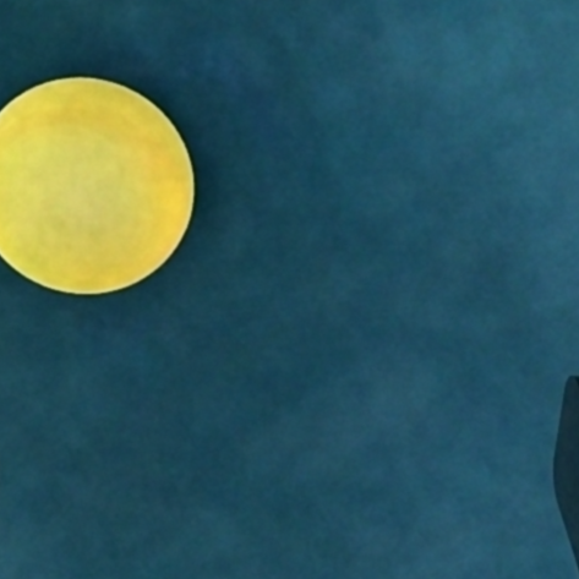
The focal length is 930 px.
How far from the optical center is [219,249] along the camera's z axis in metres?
0.25

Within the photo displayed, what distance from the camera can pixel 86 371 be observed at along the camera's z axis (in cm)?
26.4

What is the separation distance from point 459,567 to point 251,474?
0.07 metres

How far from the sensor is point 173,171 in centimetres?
21.3

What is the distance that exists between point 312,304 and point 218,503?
67mm

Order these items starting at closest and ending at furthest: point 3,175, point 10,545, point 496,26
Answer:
point 3,175 < point 496,26 < point 10,545

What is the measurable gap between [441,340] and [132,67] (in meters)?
0.11

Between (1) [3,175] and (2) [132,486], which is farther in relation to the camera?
(2) [132,486]

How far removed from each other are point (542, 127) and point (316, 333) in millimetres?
82

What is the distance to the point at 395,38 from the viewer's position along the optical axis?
239 mm

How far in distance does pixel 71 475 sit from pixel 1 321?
0.162 ft

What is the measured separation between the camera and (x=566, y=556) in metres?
0.28

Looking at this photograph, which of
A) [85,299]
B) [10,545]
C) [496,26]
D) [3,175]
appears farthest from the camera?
[10,545]

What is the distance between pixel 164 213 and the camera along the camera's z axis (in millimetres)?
212

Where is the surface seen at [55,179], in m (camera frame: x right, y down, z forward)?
(-0.049, -0.023, 0.200)

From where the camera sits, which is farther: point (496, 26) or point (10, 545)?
point (10, 545)

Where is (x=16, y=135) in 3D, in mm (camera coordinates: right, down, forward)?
(-59, -33, 204)

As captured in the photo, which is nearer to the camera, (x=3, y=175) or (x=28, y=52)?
(x=3, y=175)

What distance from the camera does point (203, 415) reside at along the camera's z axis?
10.52 inches

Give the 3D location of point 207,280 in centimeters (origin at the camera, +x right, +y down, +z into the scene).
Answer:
(-2.2, -0.2, 25.7)

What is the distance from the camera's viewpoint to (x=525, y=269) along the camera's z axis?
0.834 feet

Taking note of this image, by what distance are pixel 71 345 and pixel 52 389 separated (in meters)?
0.01

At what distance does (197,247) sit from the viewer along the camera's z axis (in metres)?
0.25
